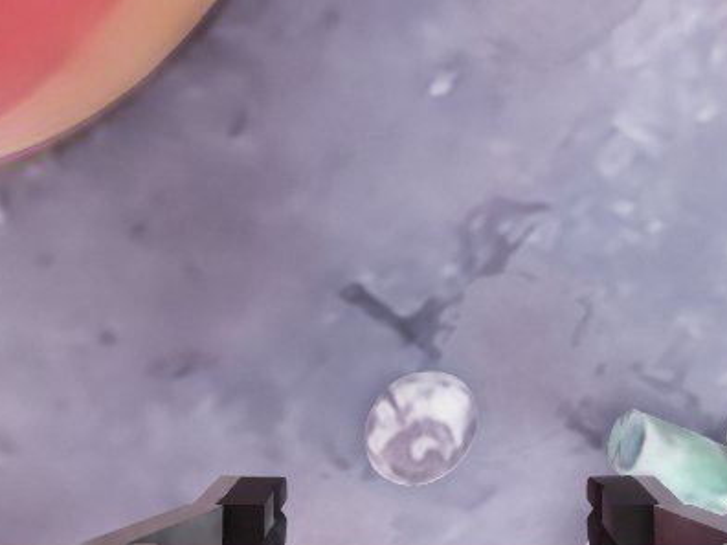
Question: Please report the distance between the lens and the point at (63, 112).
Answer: about 0.133m

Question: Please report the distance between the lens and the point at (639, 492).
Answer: about 0.108m

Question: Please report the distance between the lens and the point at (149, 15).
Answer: about 0.117m

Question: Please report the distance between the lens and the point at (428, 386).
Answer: about 0.150m

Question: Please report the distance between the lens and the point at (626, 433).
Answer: about 0.138m

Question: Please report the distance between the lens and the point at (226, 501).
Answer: about 0.115m

